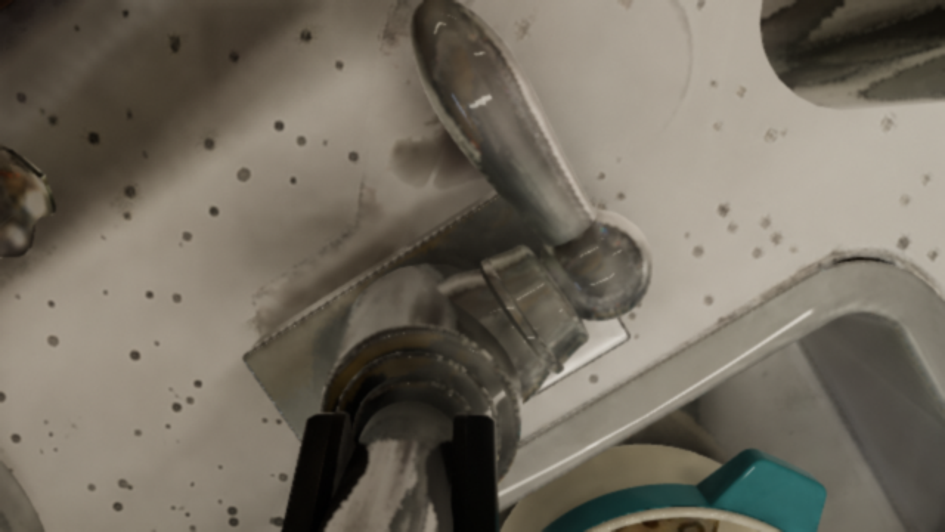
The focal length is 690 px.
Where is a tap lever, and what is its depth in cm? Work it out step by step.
Position in the image: (456, 67)
Opposite edges: (410, 32), (615, 319)
Apparent size = sqrt((615 - 410)^2 + (319 - 32)^2) = 353 px
True size: about 7.0 cm
Distance from the camera = focal length * true size / apparent size = 690 * 7.0 / 353 = 13.7 cm
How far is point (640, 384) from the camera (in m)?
0.198
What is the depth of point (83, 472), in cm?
20.5
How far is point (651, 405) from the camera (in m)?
0.198
